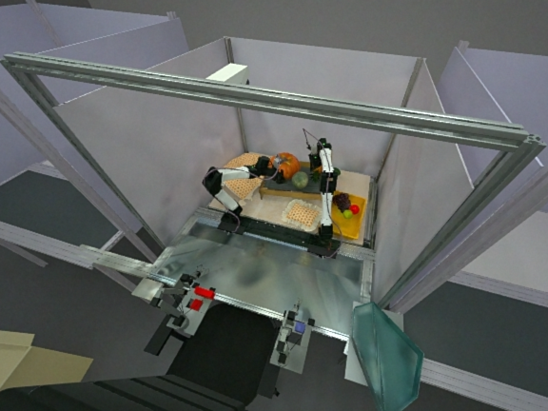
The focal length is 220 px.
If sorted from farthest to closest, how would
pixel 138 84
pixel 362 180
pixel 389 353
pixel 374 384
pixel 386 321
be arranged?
pixel 362 180, pixel 386 321, pixel 389 353, pixel 374 384, pixel 138 84

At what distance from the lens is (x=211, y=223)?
1.54m

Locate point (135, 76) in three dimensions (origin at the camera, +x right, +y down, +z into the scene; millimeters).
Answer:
(-331, -313, 578)

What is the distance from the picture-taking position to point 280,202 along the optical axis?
1.63 metres

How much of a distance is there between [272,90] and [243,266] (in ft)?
3.39

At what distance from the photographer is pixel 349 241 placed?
1367 mm

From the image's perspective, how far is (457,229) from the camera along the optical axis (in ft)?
1.78

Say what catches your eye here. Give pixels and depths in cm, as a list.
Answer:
- translucent teal container [396,381]: 88.3 cm
- orange patterned pillow [306,211]: 148.4 cm

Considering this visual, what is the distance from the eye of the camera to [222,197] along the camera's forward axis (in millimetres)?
1301

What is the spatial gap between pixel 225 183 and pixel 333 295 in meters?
1.08

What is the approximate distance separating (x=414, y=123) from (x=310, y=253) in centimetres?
103.3

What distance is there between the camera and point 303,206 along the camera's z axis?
60.39 inches

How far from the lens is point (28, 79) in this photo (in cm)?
75.1

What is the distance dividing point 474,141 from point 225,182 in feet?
4.94

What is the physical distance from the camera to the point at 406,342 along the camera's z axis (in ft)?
3.14

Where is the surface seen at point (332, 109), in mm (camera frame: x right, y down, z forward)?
(123, -200, 446)

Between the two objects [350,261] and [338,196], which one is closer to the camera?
[350,261]

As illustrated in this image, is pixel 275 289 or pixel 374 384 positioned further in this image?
pixel 275 289
